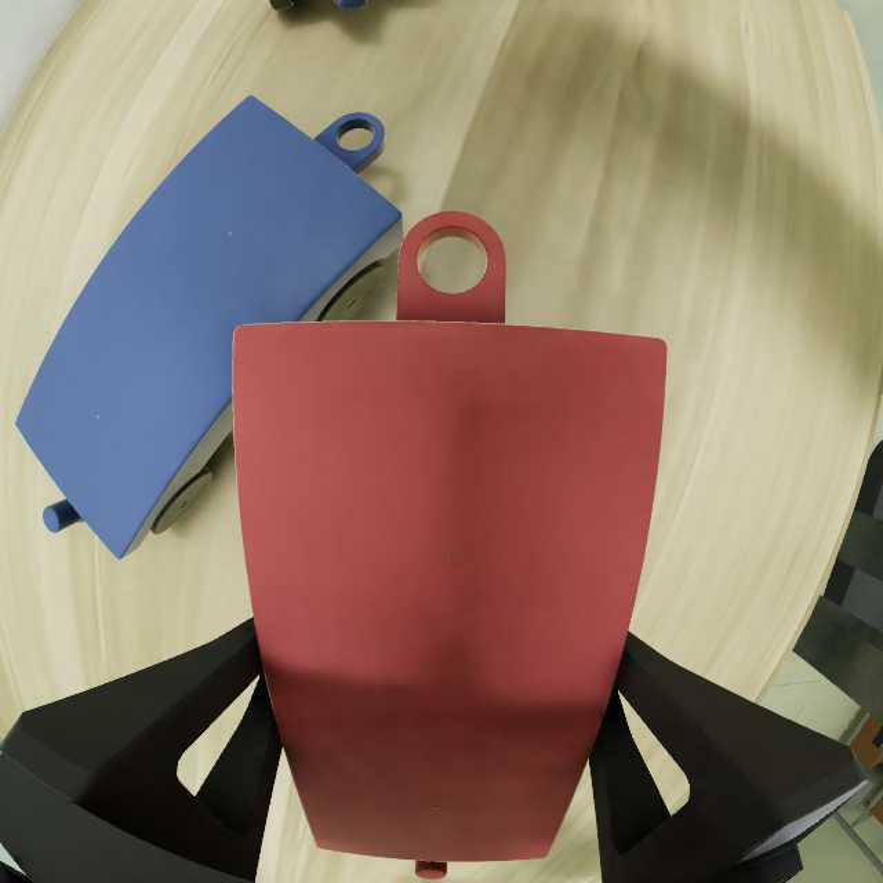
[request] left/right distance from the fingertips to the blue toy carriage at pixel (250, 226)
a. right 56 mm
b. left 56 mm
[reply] b. left 56 mm
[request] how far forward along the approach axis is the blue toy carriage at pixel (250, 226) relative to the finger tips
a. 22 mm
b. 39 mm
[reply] b. 39 mm
